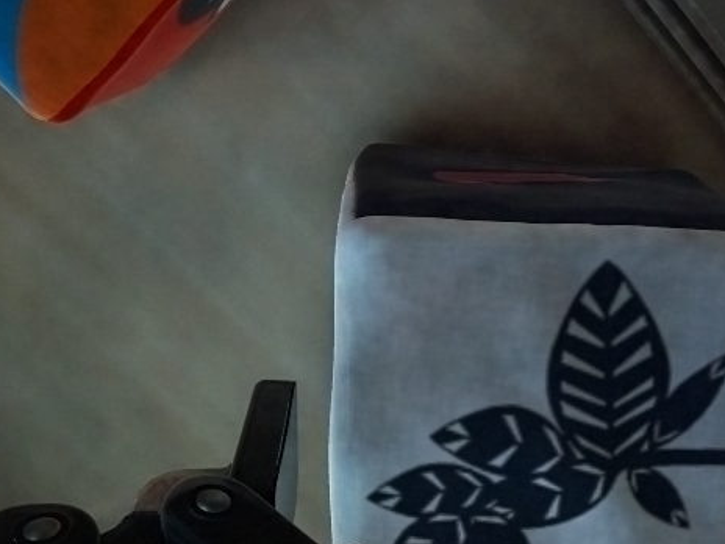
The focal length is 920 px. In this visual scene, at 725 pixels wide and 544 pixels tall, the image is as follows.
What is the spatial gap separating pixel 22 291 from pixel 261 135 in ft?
0.24

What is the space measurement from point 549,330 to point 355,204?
39 millimetres

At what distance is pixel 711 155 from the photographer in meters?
0.22

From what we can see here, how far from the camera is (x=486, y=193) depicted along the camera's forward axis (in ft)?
0.53

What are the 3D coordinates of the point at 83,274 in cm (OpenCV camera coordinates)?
(-7.0, 0.1, 23.3)

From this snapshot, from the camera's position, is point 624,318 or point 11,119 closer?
point 624,318

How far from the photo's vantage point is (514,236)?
0.15m

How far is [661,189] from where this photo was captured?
174 millimetres

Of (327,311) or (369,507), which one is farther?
(327,311)

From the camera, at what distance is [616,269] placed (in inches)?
5.99

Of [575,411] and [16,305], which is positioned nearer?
[575,411]

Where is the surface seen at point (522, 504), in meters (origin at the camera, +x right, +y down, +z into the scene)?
(0.028, 0.041, 0.161)

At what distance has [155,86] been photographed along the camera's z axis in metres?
0.22

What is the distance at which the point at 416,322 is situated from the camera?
0.500 feet

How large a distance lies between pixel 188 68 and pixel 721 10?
0.386ft

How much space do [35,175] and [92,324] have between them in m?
0.04

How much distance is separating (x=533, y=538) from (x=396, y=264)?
0.06m

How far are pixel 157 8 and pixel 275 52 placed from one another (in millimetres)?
79

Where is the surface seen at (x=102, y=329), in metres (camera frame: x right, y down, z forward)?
(-0.067, 0.015, 0.237)

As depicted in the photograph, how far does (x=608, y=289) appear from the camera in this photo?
153 mm

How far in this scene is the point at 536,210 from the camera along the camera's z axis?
6.07 inches
